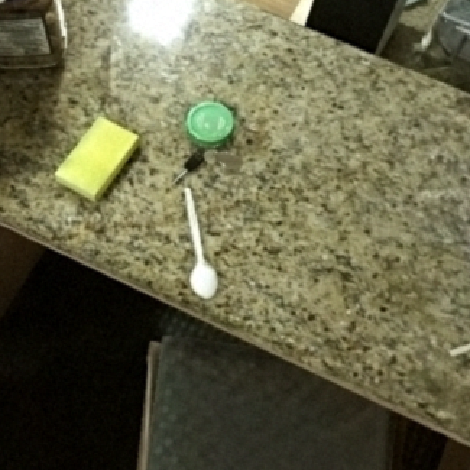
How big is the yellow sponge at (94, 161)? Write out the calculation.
True size ~ 11.6 cm
Edge pixels: (73, 190), (120, 127)
Size in the image = sqrt((120 - 73)**2 + (190 - 127)**2) = 79 px
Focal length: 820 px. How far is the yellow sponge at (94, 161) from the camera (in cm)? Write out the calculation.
Depth = focal length * true size / size in the image = 820 * 11.6 / 79 = 120.4 cm
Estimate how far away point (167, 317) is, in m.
2.102
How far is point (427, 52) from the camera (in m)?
1.366
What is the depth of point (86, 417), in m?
1.984
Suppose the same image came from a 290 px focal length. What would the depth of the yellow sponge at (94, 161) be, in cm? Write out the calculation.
Depth = focal length * true size / size in the image = 290 * 11.6 / 79 = 42.6 cm
